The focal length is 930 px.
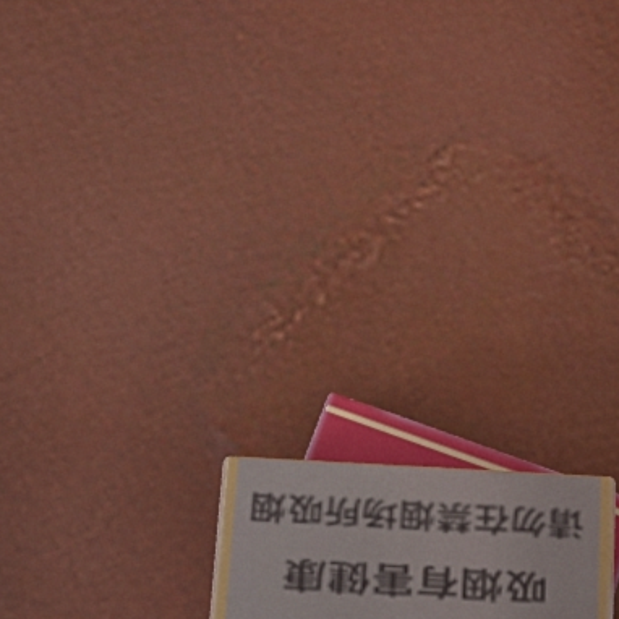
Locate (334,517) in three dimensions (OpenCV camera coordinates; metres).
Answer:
(0.003, 0.029, 0.127)

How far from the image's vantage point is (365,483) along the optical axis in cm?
12.8

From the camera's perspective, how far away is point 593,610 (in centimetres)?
12.0

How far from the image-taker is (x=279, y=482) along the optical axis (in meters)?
0.129

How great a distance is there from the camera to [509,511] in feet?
0.409

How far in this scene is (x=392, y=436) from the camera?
0.152 meters

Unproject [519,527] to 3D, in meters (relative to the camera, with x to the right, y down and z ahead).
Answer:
(0.029, 0.030, 0.124)

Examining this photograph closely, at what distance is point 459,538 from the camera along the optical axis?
0.124 m

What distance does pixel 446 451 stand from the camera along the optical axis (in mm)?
150

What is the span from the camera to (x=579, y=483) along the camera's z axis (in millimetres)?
125

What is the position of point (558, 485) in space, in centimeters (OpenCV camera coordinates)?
(3.5, 2.5, 12.5)

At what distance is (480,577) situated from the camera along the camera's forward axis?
0.123 m
